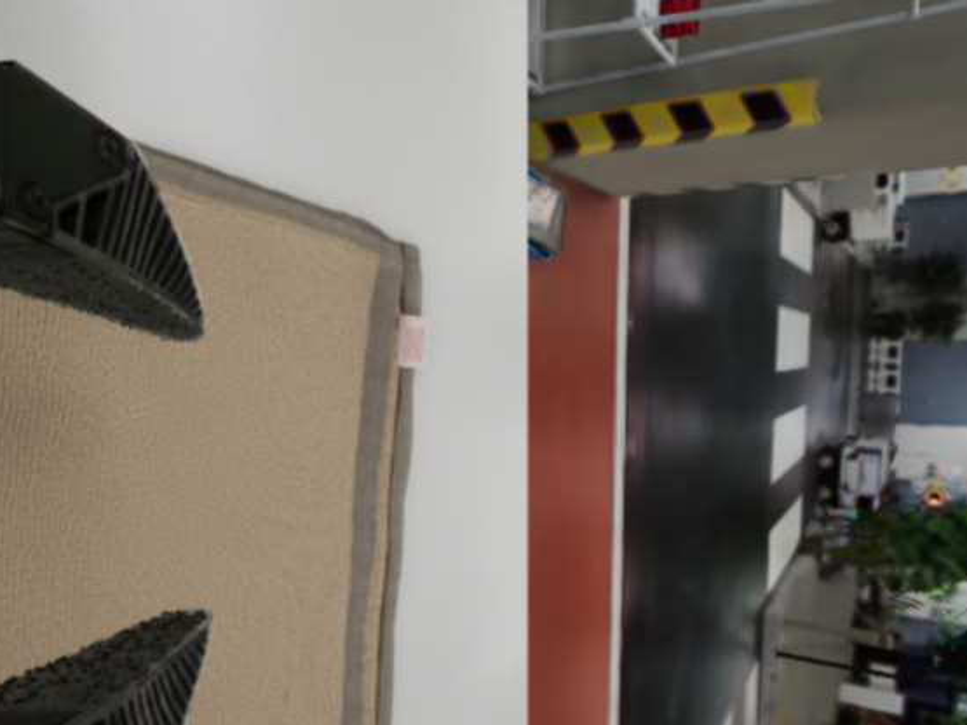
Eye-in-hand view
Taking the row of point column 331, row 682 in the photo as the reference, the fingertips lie above it.
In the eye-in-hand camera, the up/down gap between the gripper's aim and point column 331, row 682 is 11.4 cm down.
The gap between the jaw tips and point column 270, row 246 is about 17.1 cm.
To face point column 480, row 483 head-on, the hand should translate 3.2 cm right and 1.7 cm down.
